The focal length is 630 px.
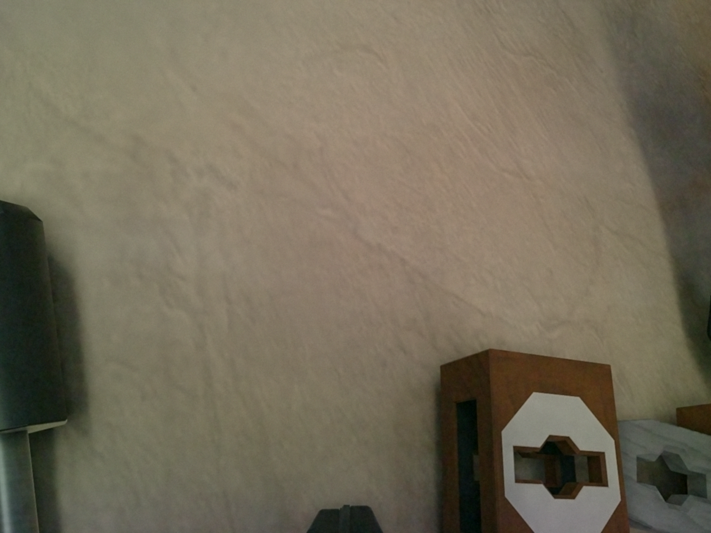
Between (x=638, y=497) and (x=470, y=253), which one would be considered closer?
(x=638, y=497)

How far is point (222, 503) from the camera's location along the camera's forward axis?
4.05 inches

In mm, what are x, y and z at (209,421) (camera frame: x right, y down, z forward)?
(-24, 26, 106)

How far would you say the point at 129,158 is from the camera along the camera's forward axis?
114 millimetres

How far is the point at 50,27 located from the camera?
4.57 inches

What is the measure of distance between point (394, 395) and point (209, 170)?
2.18 inches

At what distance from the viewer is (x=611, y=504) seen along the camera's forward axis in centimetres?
10.4

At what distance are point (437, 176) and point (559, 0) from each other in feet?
0.26

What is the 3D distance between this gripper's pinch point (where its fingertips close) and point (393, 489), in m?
0.02

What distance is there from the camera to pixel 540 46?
171 millimetres

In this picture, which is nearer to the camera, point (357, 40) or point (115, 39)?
point (115, 39)

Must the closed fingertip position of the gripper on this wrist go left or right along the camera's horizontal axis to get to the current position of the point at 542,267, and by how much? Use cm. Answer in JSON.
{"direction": "right", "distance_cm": 4.4}

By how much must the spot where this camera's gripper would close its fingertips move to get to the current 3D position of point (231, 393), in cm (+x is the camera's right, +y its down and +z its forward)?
(-2.0, -1.8, 1.6)

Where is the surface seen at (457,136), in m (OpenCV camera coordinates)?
(0.024, -0.030, 0.148)

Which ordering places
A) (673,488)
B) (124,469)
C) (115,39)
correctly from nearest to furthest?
1. (124,469)
2. (115,39)
3. (673,488)

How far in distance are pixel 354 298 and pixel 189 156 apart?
0.136ft

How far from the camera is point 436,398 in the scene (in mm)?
125

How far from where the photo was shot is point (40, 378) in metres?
0.09

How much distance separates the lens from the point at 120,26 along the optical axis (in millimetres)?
122

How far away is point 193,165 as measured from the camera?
0.12m

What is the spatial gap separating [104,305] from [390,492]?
60mm

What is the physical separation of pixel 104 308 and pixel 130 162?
0.03 metres

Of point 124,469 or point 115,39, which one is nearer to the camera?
point 124,469

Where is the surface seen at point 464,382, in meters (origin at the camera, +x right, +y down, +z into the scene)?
(0.019, 0.020, 0.109)

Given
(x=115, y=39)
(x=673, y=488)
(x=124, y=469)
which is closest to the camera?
(x=124, y=469)
